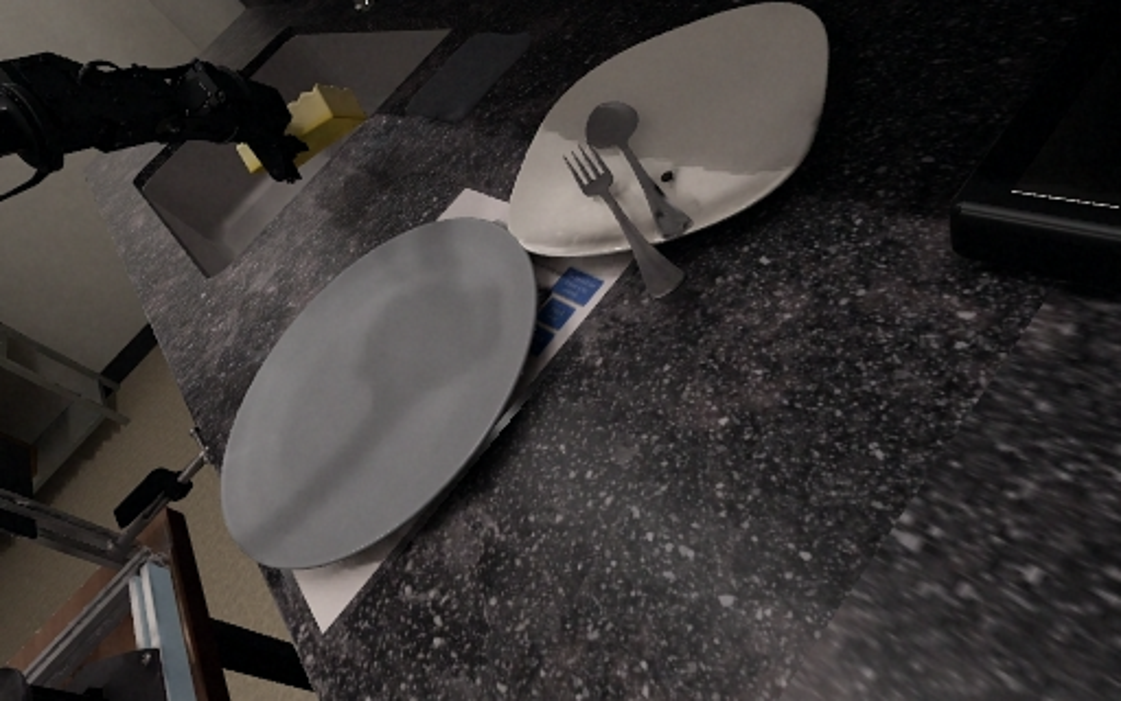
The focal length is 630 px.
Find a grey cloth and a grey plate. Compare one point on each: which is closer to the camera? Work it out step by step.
Grey cloth: pixel (445, 95), depth ≈ 66.5 cm
Grey plate: pixel (430, 386), depth ≈ 40.0 cm
Comparison: 40.0 < 66.5
Answer: grey plate
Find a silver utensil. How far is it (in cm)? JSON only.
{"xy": [616, 119], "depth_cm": 46.0}
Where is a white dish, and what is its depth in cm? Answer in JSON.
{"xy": [771, 77], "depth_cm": 39.6}
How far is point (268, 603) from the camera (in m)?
1.73
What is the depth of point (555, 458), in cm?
32.7
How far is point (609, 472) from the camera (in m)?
0.30
